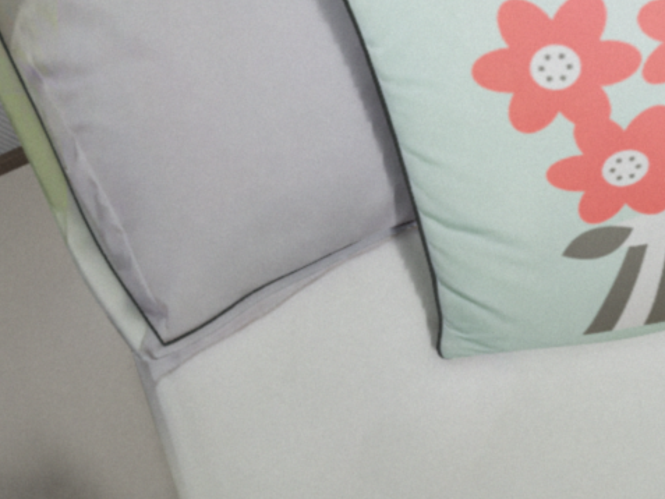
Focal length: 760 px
Looking at this photo, is the point at x=89, y=233 or the point at x=398, y=10 farther from where the picture was taken?
Answer: the point at x=89, y=233
Looking at this photo, is the point at x=35, y=142 or the green cushion located at x=597, y=28 farther from where the picture was taken?
Answer: the point at x=35, y=142
Looking at this photo, is the point at x=644, y=113 or the point at x=216, y=251 farther from where the picture was taken?
Answer: the point at x=216, y=251
The point at x=170, y=333 is less than 80 in from camera, true?
Answer: yes
does the point at x=144, y=289 sit further than 13 in away from the lens
Answer: yes
